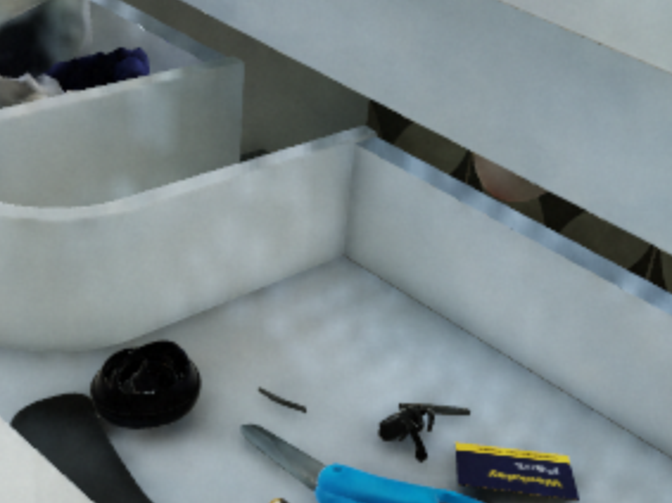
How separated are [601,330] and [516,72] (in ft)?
0.409

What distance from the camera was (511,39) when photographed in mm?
496

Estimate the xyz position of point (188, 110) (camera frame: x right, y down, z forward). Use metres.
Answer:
(-0.081, -0.078, 0.683)

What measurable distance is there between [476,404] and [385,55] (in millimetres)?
165

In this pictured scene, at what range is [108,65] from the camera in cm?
71.5

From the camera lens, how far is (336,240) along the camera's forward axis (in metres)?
0.646

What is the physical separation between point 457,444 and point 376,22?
0.638 feet

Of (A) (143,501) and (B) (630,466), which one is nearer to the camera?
(A) (143,501)

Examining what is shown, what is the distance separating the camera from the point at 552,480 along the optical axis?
19.51 inches

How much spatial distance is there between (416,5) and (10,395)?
244mm

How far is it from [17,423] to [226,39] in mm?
652

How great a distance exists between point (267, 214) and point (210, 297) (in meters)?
0.050

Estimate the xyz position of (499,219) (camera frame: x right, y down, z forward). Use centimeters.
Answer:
(7.8, -1.5, 56.5)

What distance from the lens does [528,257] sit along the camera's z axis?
1.821ft

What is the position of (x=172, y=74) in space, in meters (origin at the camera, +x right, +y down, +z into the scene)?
(-0.088, -0.096, 0.670)

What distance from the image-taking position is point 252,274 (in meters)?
0.611

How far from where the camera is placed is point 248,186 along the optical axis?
0.581 m

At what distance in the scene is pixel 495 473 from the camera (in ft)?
1.630

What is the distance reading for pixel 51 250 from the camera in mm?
530
